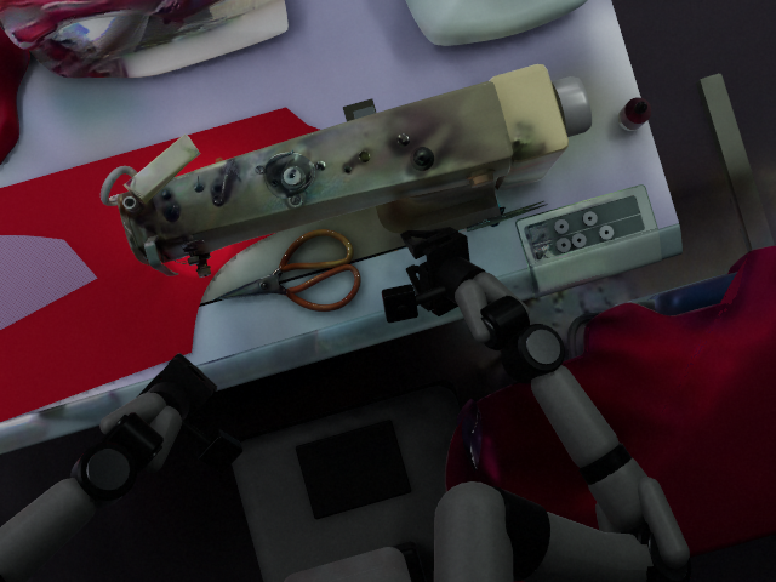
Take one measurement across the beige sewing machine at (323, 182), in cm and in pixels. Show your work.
Real size ≈ 55.7 cm
Edge pixels: (127, 238), (561, 115)
Apparent size = √((561 − 127)² + (238 − 115)²) = 451 px
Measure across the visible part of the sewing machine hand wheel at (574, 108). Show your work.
Real size ≈ 7.3 cm
Edge pixels: (565, 77), (582, 133)
Apparent size = √((582 − 565)² + (133 − 77)²) = 59 px
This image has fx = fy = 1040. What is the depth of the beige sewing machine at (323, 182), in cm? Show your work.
Distance = focal length × real size / apparent size = 1040 × 55.7 / 451 = 128.4 cm
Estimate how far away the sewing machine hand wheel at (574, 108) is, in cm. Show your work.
Distance = focal length × real size / apparent size = 1040 × 7.3 / 59 = 128.7 cm
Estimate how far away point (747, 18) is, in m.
2.31
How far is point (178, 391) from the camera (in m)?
1.27
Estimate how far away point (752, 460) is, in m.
1.82
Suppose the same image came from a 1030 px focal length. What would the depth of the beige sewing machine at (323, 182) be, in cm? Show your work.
Distance = focal length × real size / apparent size = 1030 × 55.7 / 451 = 127.2 cm
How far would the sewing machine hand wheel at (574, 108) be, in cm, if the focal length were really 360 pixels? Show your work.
Distance = focal length × real size / apparent size = 360 × 7.3 / 59 = 44.5 cm
